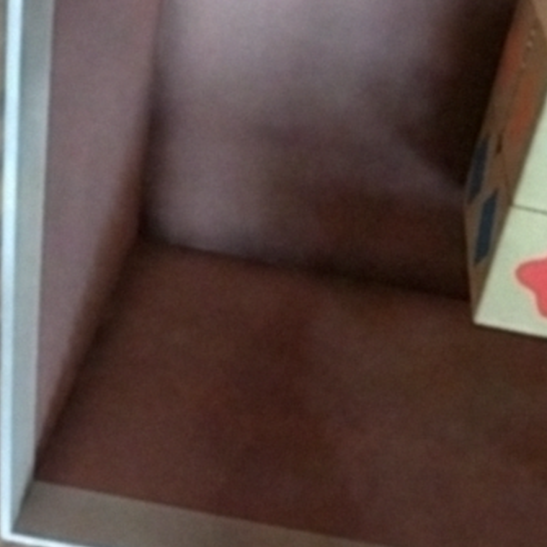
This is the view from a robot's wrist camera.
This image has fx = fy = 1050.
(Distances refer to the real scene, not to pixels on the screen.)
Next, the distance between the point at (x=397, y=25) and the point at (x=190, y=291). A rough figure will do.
About 7 centimetres.
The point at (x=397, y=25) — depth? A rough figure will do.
About 21 centimetres.
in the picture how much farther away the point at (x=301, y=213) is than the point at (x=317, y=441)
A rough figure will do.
About 4 centimetres.
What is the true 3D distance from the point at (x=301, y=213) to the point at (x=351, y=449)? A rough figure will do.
About 6 centimetres.
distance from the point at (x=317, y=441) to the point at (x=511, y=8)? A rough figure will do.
About 9 centimetres.
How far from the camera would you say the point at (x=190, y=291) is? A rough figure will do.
About 23 centimetres.
